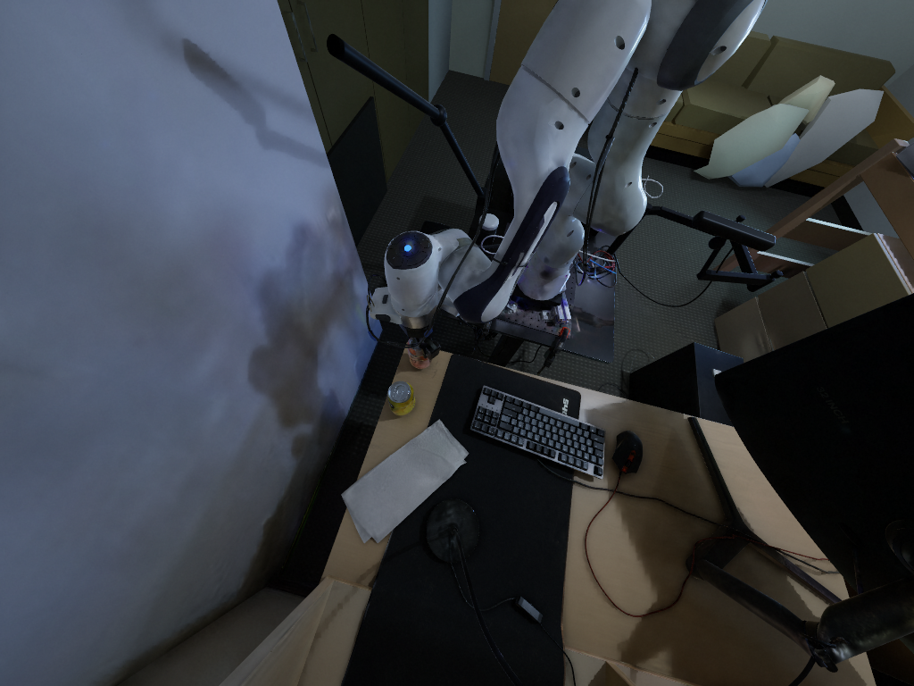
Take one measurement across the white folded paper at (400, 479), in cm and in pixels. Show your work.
True span ≈ 13.6 cm
Opposite edges: (383, 460), (421, 503)
Span in pixels = sqrt((421 - 383)^2 + (503 - 460)^2) = 57 px
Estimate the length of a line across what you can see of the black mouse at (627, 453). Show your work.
True span ≈ 11.3 cm
Opposite edges: (627, 430), (627, 474)
Span in pixels = 474 - 430 = 44 px
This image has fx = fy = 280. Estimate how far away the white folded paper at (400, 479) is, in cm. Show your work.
Distance from the camera = focal length * true span / span in pixels = 280 * 13.6 / 57 = 66.8 cm
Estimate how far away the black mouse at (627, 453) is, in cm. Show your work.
Distance from the camera = focal length * true span / span in pixels = 280 * 11.3 / 44 = 71.9 cm
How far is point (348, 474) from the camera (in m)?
1.37
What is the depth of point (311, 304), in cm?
90.5
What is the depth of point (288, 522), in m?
1.12
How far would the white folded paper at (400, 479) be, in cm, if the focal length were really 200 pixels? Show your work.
Distance from the camera = focal length * true span / span in pixels = 200 * 13.6 / 57 = 47.7 cm
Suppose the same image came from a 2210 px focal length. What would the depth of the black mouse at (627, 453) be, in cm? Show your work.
Distance from the camera = focal length * true span / span in pixels = 2210 * 11.3 / 44 = 567.6 cm
